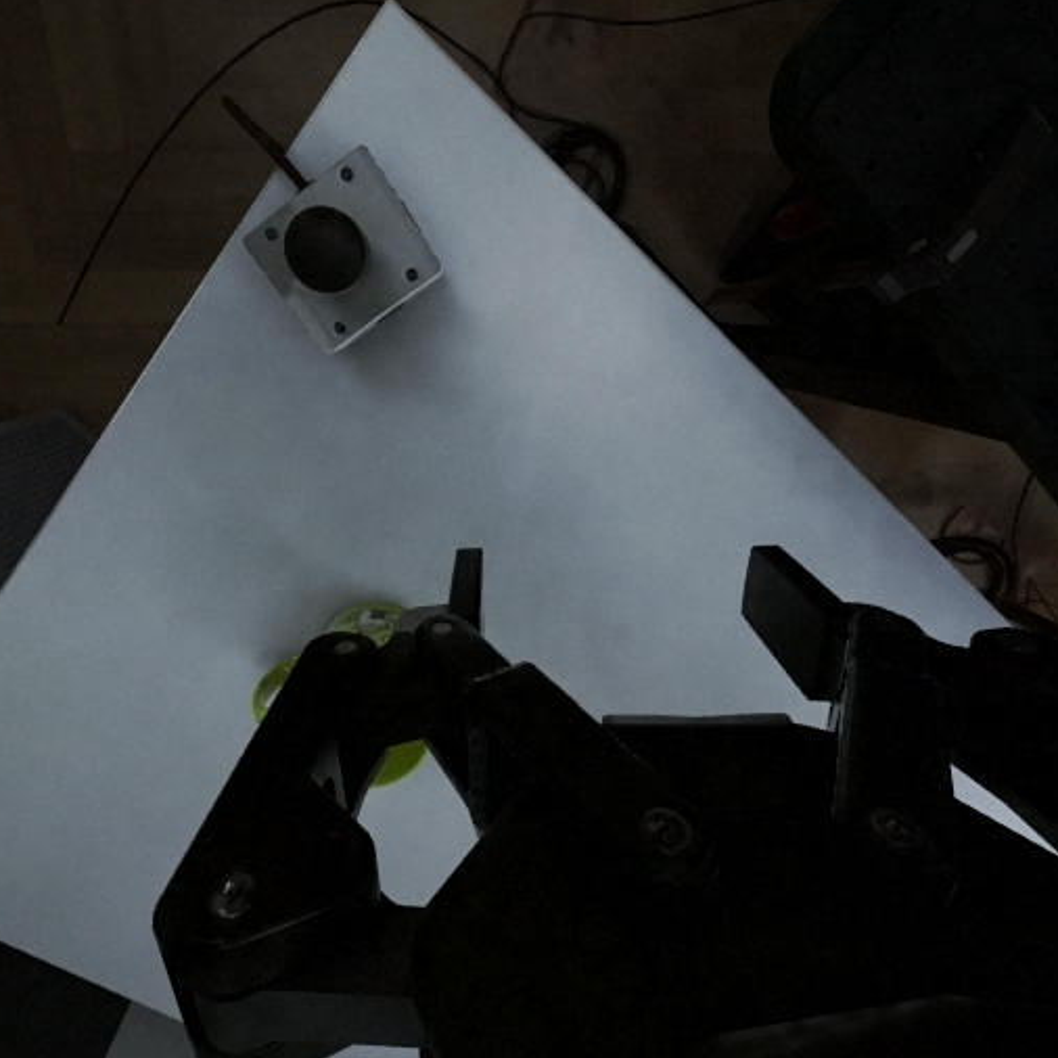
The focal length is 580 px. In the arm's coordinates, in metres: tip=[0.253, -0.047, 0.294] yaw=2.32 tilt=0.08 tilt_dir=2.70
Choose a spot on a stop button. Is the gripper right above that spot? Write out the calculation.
Stop button: at (366, 249)
Where the gripper would land: (516, 417)
Offset right in the image ≈ -0.079 m
Offset up in the image ≈ 0.098 m
Image right, in the arm's axes = (cos(yaw), sin(yaw)) = (cos(2.32), sin(2.32)) = (-0.681, 0.732)
Image up, in the arm's axes = (-sin(yaw), cos(yaw)) = (-0.732, -0.681)
Move = offset right × image right + offset up × image up = -0.079 × (-0.681, 0.732) + 0.098 × (-0.732, -0.681) = (-0.018, -0.125) m
Goal = tip + move = (0.253, -0.047) + (-0.018, -0.125) = (0.235, -0.172) m
Distance to move = √((-0.018)² + (-0.125)²) = 0.126 m
Lined up (within 0.02 m)? 0.126 ≥ 0.02, so no
